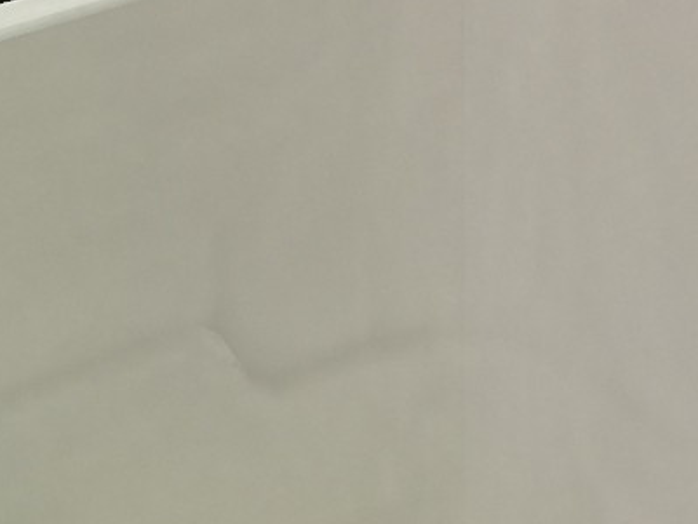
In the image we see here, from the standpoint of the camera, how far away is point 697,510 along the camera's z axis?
26.7 cm

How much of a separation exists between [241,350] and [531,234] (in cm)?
4.9

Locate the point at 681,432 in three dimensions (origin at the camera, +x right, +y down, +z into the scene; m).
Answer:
(0.049, 0.025, 0.267)

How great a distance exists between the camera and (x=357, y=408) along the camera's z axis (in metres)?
0.295

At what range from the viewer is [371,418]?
11.69 inches

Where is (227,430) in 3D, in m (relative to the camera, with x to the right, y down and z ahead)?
(-0.019, 0.027, 0.282)

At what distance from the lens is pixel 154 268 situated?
0.875ft

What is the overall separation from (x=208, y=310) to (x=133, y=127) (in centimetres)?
3.4

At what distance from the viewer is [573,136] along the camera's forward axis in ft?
0.887

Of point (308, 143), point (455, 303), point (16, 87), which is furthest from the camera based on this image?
point (455, 303)

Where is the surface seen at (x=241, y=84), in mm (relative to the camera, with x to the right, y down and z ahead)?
(-16, -26, 262)

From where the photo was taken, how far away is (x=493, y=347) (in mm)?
295

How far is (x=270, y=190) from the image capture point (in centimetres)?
27.2

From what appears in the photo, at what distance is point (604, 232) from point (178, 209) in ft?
0.209

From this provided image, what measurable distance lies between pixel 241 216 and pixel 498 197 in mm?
42

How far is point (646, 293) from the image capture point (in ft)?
0.870

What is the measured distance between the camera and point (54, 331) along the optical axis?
10.31 inches

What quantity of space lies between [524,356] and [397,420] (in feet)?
0.079

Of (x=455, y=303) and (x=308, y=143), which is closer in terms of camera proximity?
(x=308, y=143)

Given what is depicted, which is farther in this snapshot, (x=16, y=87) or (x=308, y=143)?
(x=308, y=143)

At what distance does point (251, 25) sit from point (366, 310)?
56 mm

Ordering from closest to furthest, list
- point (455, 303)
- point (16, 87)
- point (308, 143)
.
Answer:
point (16, 87)
point (308, 143)
point (455, 303)
